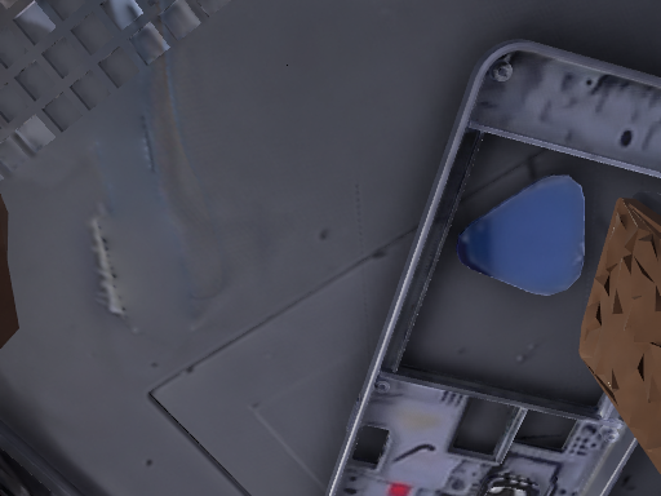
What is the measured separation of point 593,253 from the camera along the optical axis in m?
0.143

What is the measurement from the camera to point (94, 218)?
0.140 meters

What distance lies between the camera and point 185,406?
0.533ft

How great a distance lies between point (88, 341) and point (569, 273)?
0.120m

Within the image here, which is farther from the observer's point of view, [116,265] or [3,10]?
[116,265]

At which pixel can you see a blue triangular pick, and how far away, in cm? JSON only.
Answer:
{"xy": [498, 248], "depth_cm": 13.9}

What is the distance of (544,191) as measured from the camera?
0.438 feet

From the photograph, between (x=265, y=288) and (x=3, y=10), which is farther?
(x=265, y=288)

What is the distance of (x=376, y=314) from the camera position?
0.494 feet

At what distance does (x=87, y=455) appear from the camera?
0.169 meters

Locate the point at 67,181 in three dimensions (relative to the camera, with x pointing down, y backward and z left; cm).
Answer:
(-1.5, -13.7, 6.0)

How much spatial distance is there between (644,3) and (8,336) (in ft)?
0.427

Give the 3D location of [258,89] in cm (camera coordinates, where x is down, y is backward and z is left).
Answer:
(-3.4, -12.8, 1.5)

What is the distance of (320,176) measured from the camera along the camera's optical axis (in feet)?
0.445

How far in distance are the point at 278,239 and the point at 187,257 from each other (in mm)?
22

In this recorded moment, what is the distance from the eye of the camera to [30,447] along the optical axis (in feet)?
0.550

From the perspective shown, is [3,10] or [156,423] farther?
[156,423]

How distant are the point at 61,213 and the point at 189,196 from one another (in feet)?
0.100
